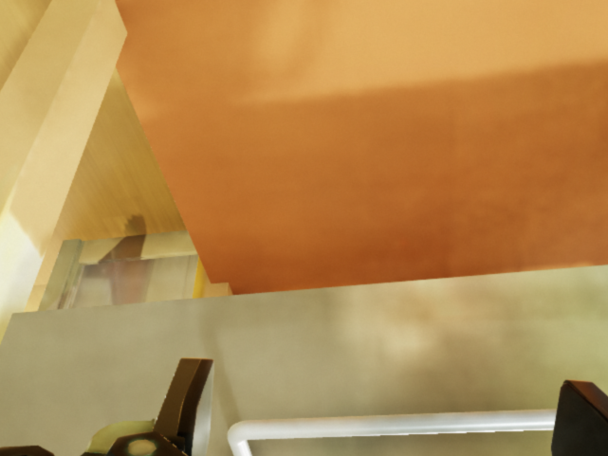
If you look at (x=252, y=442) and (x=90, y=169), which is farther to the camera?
(x=90, y=169)

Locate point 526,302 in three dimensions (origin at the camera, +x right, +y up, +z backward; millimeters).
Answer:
(116, -39, -326)

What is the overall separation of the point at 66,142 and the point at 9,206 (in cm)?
11.1

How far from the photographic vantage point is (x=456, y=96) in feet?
2.50

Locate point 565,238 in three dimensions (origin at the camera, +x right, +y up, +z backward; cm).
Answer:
(40.2, -1.6, -96.2)

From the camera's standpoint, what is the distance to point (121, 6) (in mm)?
671

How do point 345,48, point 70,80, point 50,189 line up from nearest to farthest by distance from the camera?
point 50,189 → point 70,80 → point 345,48

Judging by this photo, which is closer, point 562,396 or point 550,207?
point 562,396

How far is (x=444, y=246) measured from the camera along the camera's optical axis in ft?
3.21

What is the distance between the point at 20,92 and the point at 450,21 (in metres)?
0.45

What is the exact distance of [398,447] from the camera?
0.29 m

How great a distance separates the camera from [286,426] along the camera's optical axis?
0.854 feet

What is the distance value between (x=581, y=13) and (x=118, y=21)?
509mm

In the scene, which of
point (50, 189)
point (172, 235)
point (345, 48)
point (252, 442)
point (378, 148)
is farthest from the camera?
point (172, 235)

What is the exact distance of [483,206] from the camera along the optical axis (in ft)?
2.98

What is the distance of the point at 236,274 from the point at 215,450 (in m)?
0.74

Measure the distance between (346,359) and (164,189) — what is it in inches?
39.19

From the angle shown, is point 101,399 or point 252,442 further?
point 101,399

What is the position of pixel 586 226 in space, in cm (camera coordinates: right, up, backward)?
(42.4, 0.3, -94.1)

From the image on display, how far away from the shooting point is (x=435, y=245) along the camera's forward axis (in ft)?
3.20

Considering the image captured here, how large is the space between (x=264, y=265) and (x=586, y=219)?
49.9 centimetres

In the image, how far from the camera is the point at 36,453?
100mm

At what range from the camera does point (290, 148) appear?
0.83 metres
